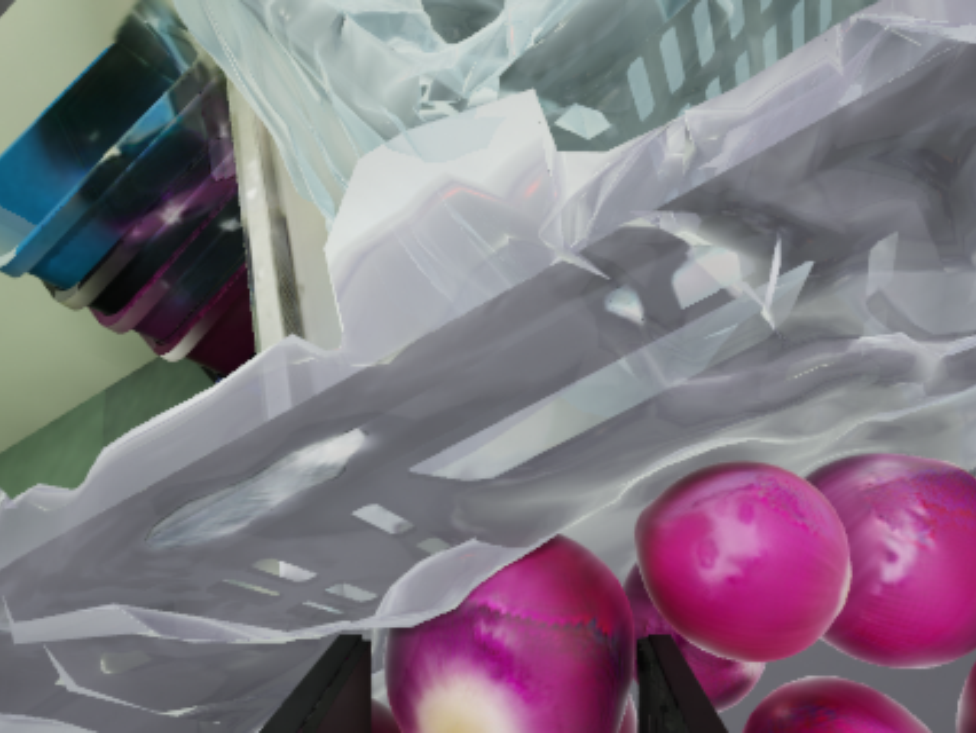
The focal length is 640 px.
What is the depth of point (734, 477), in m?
0.20
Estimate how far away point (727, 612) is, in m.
0.18
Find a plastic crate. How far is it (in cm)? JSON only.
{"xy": [227, 505], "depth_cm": 14.9}
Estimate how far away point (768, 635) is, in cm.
18.1
